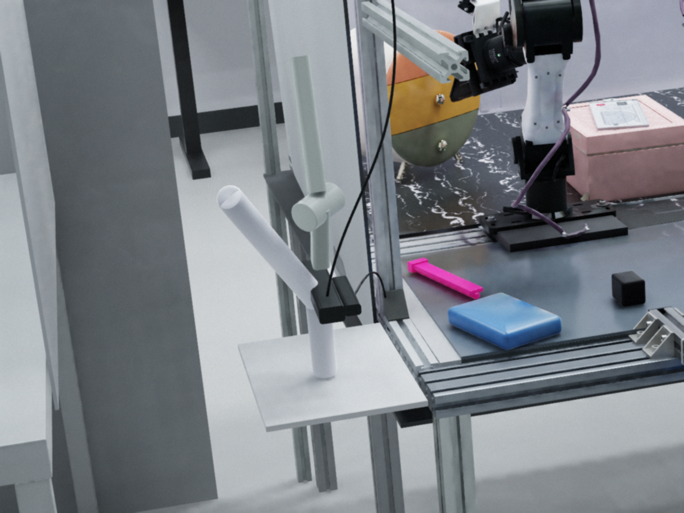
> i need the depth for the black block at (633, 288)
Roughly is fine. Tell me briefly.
Looks like 197 centimeters.
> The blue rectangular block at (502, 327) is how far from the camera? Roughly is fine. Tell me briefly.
Around 189 centimeters.
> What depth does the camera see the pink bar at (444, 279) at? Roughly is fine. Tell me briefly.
Around 210 centimeters.
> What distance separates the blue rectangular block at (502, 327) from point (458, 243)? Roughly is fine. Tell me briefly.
Estimated: 43 centimeters.
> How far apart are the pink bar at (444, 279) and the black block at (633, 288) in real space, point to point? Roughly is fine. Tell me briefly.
My estimate is 27 centimeters.
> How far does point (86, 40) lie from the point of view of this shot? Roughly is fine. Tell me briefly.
Roughly 292 centimeters.
